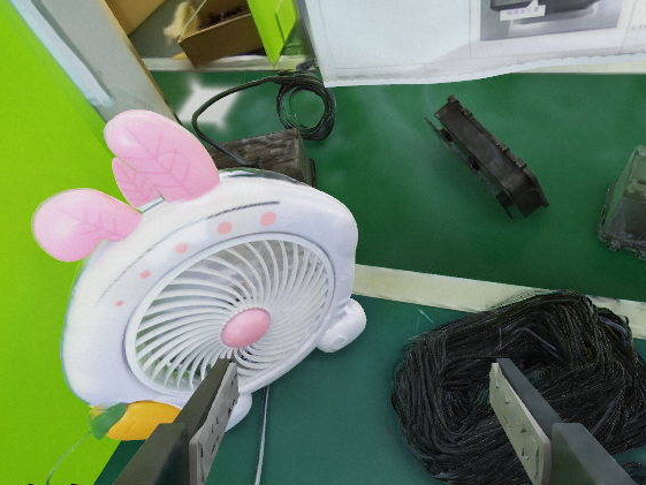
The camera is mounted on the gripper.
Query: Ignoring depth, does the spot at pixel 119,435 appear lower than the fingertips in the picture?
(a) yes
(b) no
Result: a
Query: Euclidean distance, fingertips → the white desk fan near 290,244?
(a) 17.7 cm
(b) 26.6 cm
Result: b
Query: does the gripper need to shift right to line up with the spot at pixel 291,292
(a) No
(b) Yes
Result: a
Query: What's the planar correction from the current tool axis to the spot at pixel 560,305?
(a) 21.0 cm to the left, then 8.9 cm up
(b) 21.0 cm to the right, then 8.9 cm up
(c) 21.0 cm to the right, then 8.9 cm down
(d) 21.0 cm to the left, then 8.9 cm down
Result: c
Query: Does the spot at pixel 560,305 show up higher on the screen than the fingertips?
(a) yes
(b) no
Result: a
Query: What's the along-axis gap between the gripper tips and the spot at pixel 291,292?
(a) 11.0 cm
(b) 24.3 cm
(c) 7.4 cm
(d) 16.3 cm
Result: b
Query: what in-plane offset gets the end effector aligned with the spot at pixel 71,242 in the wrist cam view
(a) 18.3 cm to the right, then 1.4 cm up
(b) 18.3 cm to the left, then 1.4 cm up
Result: b
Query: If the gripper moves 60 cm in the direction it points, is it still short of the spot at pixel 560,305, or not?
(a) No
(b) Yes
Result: a
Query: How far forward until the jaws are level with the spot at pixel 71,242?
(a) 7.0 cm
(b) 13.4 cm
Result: b
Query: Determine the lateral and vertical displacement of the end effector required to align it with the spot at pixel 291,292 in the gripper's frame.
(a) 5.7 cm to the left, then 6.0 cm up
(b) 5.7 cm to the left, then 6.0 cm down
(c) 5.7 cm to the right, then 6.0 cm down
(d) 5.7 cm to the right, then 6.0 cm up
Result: b
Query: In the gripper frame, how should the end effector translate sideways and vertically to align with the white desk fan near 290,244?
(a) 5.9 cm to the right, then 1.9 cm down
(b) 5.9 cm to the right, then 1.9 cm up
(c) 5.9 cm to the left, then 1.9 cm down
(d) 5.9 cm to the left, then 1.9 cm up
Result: c
